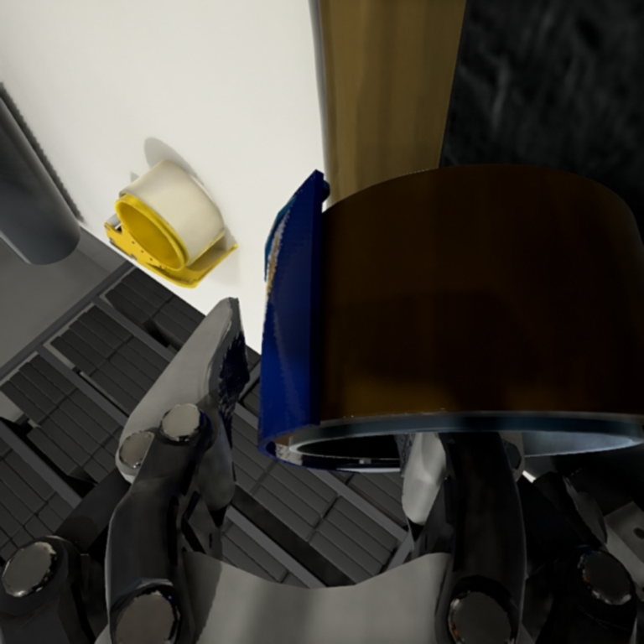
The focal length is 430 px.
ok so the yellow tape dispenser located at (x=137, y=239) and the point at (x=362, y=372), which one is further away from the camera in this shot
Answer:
yellow tape dispenser located at (x=137, y=239)
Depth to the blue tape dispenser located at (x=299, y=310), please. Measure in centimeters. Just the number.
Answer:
8.6
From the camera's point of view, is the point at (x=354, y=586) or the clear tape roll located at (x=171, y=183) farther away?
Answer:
clear tape roll located at (x=171, y=183)
